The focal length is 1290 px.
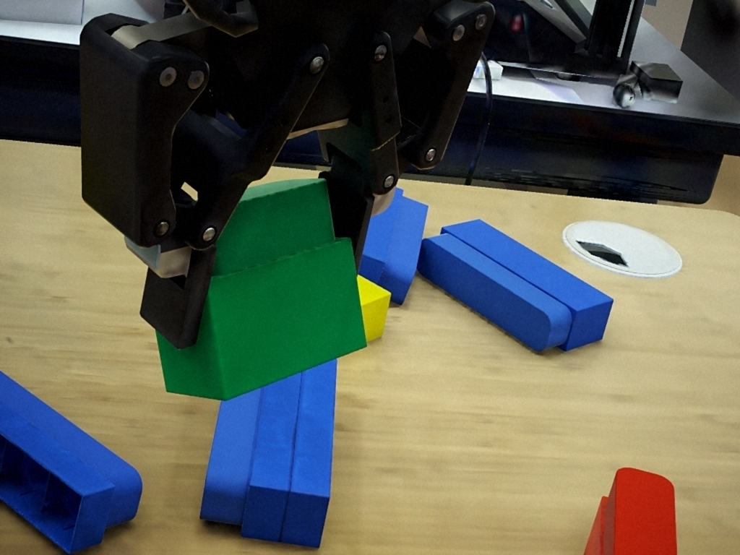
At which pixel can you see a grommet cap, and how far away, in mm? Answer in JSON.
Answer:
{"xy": [651, 256], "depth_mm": 989}

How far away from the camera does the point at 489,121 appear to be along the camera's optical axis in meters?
1.153

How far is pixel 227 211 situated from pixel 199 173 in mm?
13

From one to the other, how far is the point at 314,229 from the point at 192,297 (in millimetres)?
54

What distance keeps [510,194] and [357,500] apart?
45.7cm

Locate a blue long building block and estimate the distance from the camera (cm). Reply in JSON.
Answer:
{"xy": [298, 530], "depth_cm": 60.8}

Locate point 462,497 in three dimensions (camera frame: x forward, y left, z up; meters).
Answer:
(0.672, -0.048, -0.114)

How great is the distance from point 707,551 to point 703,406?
151 mm

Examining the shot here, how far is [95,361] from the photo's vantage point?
0.724 m

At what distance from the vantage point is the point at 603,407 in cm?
78.0

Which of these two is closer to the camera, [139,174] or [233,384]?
[139,174]

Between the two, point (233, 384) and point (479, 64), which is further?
point (479, 64)

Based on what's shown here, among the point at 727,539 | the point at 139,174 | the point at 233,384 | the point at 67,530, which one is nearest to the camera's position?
the point at 139,174

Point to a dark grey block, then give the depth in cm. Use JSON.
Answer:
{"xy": [663, 89], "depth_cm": 121.1}

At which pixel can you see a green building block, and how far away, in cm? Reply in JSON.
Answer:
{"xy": [285, 293], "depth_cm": 41.0}

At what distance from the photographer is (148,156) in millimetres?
336

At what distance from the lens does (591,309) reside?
0.828 metres

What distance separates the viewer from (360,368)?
2.521ft

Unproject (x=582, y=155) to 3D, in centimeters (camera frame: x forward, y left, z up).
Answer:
(122.4, -20.1, 11.6)

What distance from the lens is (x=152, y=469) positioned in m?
0.646

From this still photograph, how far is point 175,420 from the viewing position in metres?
0.687
